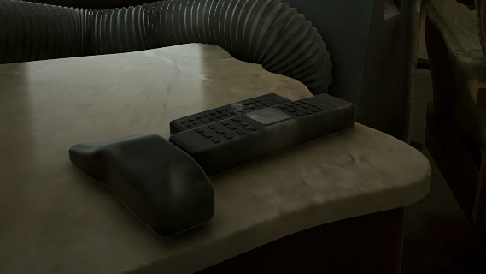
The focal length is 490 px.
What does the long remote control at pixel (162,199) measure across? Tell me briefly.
Approximately 53 mm.

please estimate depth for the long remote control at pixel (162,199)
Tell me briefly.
Estimated at 303 mm.

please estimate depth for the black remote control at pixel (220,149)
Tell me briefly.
Somewhere near 393 mm.

